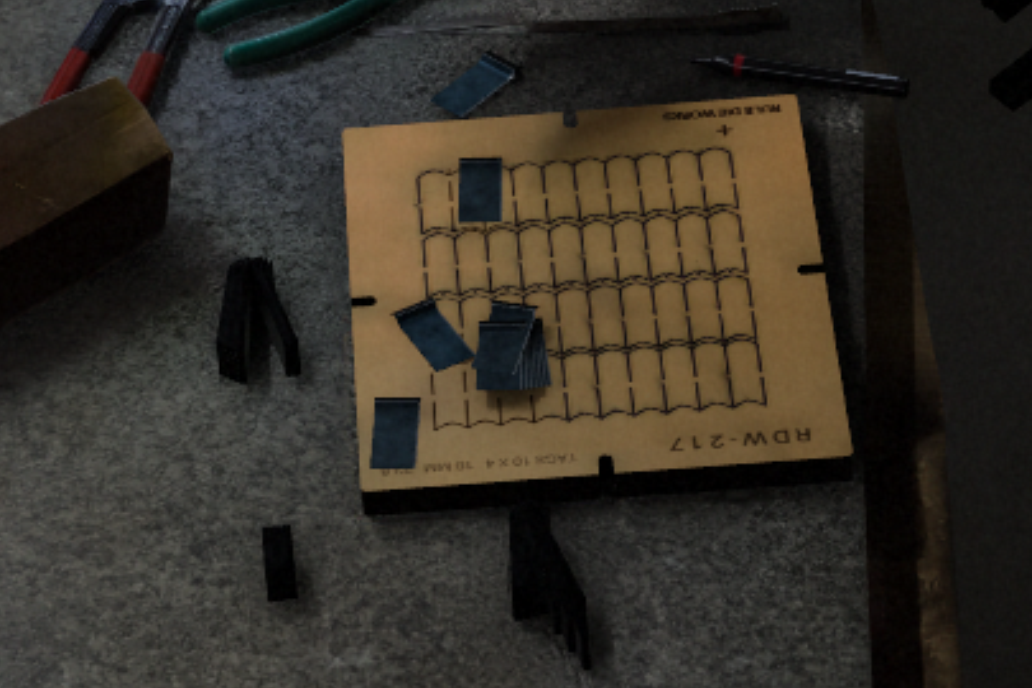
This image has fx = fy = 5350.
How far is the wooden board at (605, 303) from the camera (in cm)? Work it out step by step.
Physical span ≈ 25.1 cm
Edge pixels: (351, 322), (825, 287)
Span in pixels = √((825 − 351)² + (322 − 287)²) = 475 px
Distance from the camera = focal length × physical span / span in pixels = 5350 × 25.1 / 475 = 282.7 cm
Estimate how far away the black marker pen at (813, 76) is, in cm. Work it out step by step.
Physical span ≈ 12.6 cm
Edge pixels: (688, 59), (909, 89)
Span in pixels = √((909 − 688)² + (89 − 59)²) = 223 px
Distance from the camera = focal length × physical span / span in pixels = 5350 × 12.6 / 223 = 302.3 cm
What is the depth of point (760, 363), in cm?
278.9
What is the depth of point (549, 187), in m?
2.906
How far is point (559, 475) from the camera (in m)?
2.739
